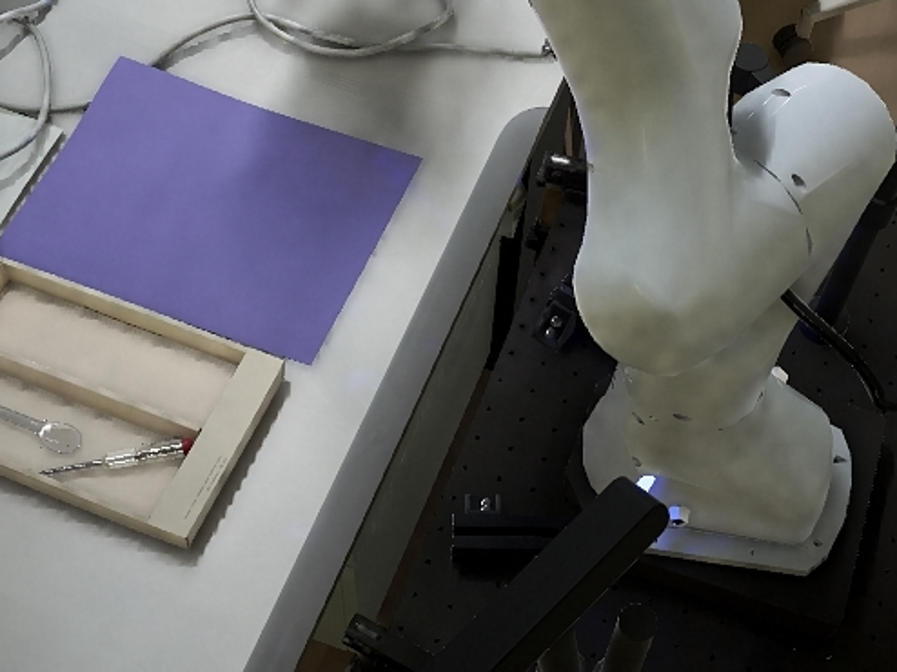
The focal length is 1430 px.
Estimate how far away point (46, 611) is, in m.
1.136
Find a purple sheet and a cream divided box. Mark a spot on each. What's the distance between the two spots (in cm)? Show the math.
Purple sheet: at (216, 169), depth ~ 139.0 cm
Cream divided box: at (157, 385), depth ~ 125.4 cm
Gap in the image plane ~ 20.4 cm
Depth gap = 139.0 - 125.4 = 13.6 cm
Distance = sqrt(gap in the image plane**2 + depth gap**2) = sqrt(20.4**2 + 13.6**2) = 24.5 cm
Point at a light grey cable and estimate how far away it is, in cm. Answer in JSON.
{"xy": [198, 31], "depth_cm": 146.5}
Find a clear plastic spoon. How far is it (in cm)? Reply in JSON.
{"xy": [64, 440], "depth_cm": 121.4}
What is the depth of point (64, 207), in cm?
134.9
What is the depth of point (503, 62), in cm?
150.3
